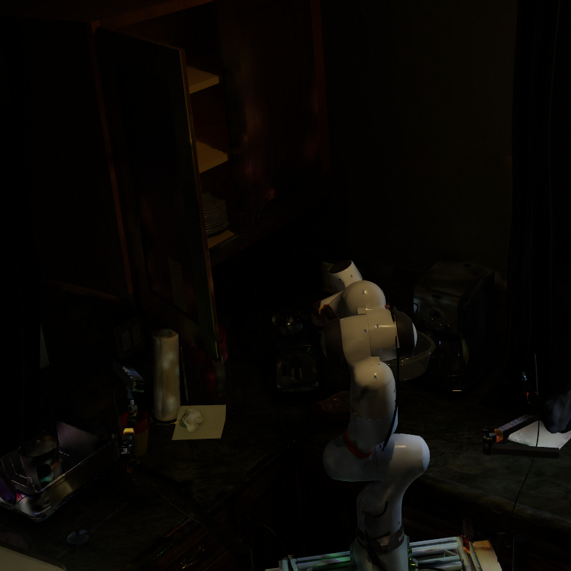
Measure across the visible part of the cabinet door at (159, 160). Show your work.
True size ≈ 75.3 cm
Opposite edges: (140, 37), (187, 341)
Apparent size = sqrt((187 - 140)^2 + (341 - 37)^2) = 308 px
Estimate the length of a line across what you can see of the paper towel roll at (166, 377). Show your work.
True size ≈ 29.2 cm
Opposite edges: (164, 328), (168, 420)
Apparent size = sqrt((168 - 164)^2 + (420 - 328)^2) = 92 px
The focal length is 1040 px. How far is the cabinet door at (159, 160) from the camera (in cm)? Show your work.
Distance from the camera = focal length * true size / apparent size = 1040 * 75.3 / 308 = 254.3 cm
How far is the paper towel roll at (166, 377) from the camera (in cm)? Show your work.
Distance from the camera = focal length * true size / apparent size = 1040 * 29.2 / 92 = 330.1 cm
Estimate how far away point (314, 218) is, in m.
3.587
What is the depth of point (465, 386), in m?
3.213
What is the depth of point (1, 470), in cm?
261.1
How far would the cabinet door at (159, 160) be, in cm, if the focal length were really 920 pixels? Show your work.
Distance from the camera = focal length * true size / apparent size = 920 * 75.3 / 308 = 224.9 cm
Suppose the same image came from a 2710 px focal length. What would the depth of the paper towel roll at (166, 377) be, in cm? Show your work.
Distance from the camera = focal length * true size / apparent size = 2710 * 29.2 / 92 = 860.1 cm
